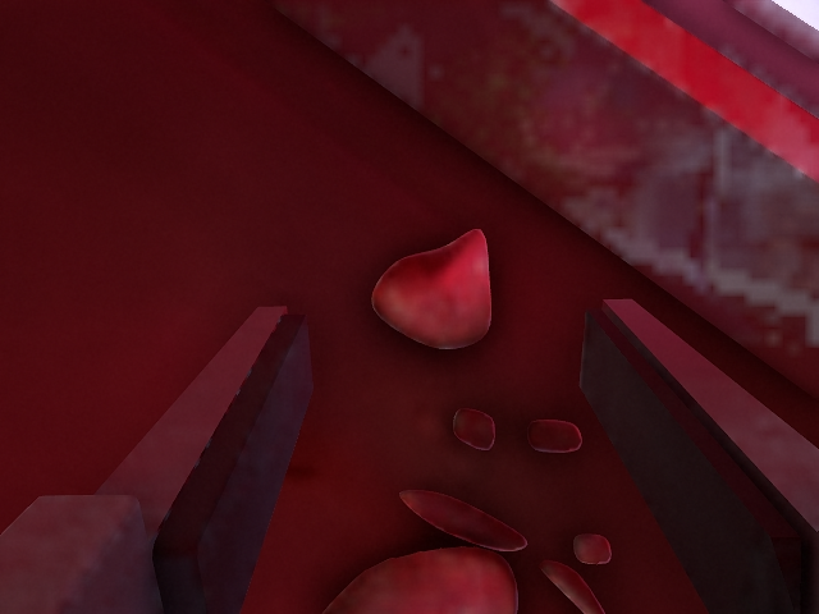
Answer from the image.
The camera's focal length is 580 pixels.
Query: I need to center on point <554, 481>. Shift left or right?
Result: Right.
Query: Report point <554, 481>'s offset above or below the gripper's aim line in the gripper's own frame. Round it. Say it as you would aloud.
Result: Three centimetres down.
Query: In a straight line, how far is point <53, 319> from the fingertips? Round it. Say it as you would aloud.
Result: Eight centimetres.
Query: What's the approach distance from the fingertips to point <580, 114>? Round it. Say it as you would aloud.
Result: One centimetre.
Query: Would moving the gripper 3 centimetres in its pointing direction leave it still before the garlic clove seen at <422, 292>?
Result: Nope.
